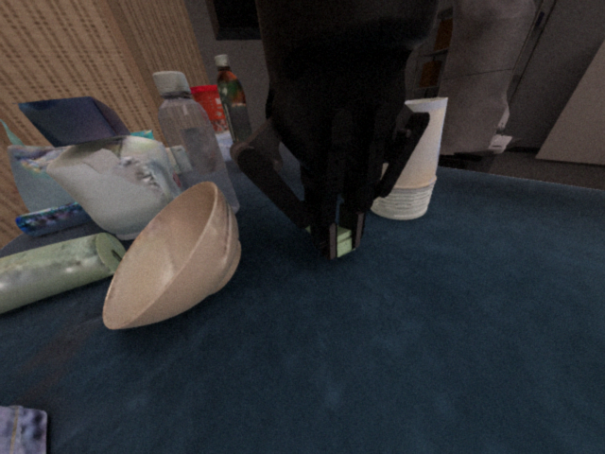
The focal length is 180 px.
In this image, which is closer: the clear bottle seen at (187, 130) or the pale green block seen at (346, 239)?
The pale green block.
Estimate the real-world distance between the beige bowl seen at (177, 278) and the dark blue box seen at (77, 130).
Roughly 20.7 cm.
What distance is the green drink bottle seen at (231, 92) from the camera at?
Roughly 38.8 cm.
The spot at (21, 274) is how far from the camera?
Roughly 15.3 cm.
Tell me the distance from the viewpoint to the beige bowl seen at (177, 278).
Roughly 9.4 cm.
